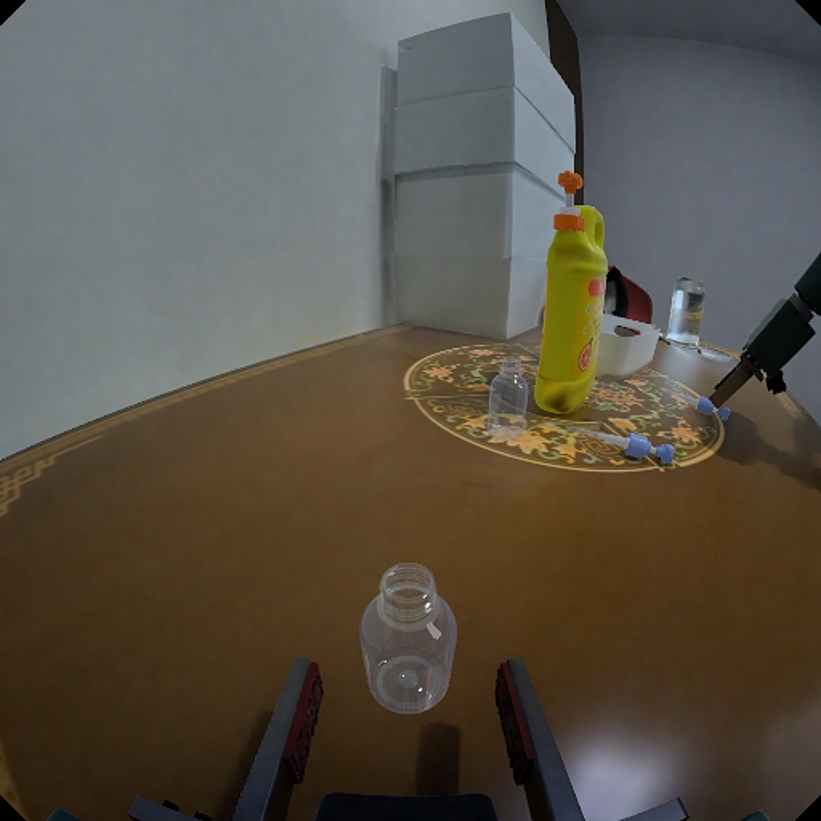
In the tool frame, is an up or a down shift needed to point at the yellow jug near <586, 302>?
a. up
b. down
a
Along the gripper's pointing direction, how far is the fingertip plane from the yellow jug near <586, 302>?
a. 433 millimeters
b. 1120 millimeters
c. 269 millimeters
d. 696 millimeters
c
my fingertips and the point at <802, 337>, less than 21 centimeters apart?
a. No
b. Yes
a
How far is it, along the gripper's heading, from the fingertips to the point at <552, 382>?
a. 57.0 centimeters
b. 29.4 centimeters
b
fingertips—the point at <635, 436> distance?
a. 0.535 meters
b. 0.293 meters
b
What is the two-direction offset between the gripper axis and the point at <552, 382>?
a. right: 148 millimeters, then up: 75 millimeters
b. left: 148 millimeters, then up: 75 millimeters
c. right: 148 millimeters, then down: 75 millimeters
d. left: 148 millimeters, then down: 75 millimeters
a
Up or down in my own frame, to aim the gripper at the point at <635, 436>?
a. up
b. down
a
